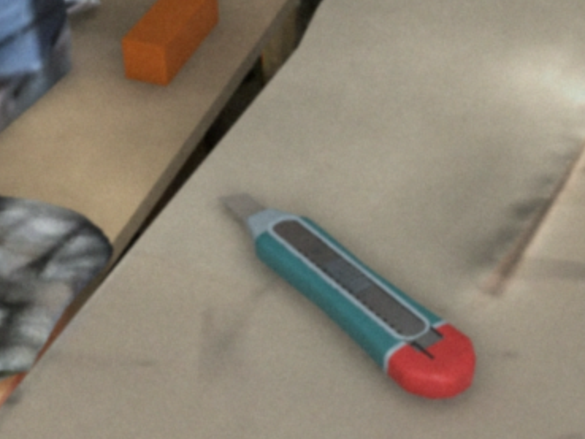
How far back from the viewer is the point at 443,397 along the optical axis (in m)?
0.417

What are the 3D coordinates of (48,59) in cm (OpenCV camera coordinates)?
(-15.6, -10.2, 64.0)

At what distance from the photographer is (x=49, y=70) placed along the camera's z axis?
0.644m

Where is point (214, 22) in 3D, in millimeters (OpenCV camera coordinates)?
(-55, -141, 714)

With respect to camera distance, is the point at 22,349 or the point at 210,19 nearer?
the point at 22,349

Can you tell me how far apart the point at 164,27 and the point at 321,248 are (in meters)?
0.252

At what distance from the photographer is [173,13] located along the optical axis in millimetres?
670

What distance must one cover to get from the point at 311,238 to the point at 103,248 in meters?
0.101

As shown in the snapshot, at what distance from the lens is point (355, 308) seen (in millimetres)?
440

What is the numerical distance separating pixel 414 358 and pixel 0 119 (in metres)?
0.321

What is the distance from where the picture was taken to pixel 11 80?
1.997 ft

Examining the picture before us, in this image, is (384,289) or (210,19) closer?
(384,289)

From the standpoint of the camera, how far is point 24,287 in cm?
46.6

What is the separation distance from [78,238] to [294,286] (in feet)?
0.363

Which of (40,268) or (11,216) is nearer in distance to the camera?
(40,268)

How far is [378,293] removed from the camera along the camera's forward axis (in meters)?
0.446

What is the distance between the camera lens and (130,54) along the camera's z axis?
0.648 metres
